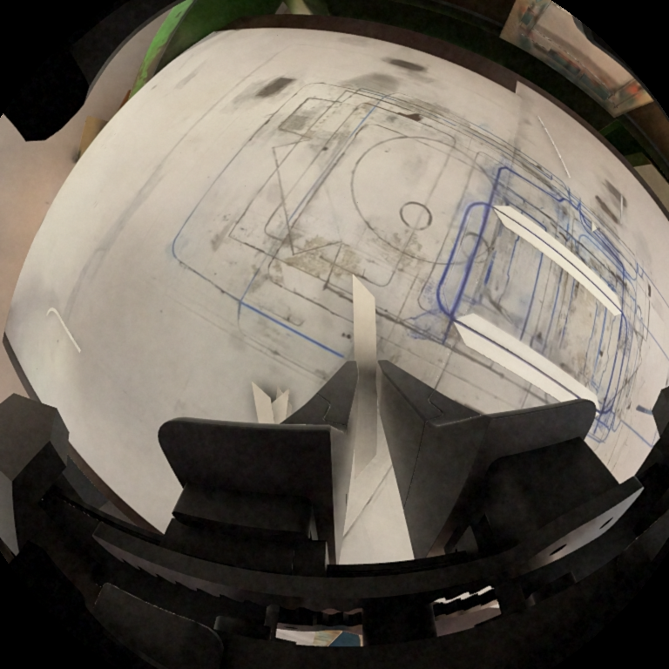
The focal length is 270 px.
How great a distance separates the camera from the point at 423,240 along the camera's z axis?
0.156 meters

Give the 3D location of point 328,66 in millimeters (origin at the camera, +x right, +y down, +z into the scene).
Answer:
(-6, -265, 180)

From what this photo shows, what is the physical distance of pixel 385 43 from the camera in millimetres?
186

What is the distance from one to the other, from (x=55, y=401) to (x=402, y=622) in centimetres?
29.8

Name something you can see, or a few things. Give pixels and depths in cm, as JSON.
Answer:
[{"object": "white strip", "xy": [260, 402], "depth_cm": 14.5}]

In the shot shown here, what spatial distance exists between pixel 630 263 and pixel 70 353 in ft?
1.723

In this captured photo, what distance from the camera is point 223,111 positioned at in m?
0.176

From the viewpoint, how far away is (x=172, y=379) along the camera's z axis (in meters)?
0.152

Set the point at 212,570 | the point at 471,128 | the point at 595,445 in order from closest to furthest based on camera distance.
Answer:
the point at 212,570 < the point at 595,445 < the point at 471,128

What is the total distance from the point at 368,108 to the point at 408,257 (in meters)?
0.141

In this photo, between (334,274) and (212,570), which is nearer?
(212,570)

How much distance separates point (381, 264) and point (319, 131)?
0.392 ft

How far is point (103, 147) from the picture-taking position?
183mm

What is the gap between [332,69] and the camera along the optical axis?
179 mm

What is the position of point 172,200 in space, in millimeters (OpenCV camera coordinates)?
(-123, -101, 166)

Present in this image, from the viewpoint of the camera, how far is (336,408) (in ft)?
0.214

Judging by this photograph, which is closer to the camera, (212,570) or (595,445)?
(212,570)

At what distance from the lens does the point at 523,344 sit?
147 millimetres
